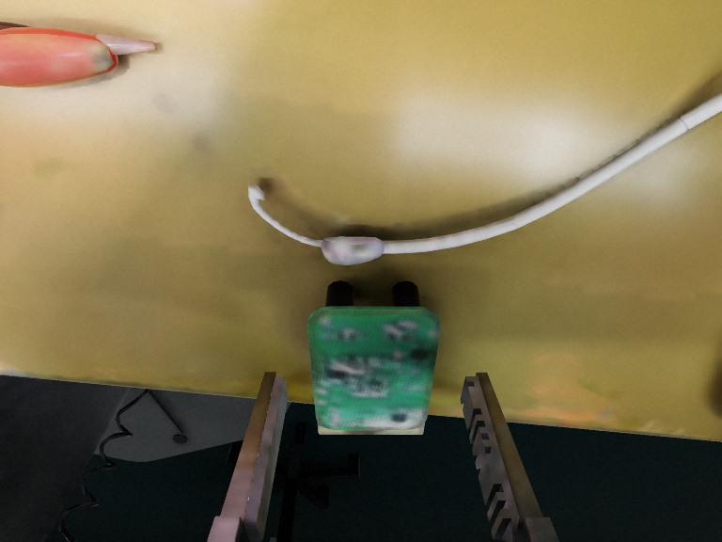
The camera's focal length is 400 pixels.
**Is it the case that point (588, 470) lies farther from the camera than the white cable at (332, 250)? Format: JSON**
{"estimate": true}

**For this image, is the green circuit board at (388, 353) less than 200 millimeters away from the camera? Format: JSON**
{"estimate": true}

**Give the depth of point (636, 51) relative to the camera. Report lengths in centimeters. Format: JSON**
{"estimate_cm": 10}

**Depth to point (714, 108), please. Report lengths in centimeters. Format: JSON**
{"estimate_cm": 10}

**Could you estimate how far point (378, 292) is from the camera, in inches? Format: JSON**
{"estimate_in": 6}

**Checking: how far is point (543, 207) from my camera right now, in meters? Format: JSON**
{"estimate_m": 0.12}

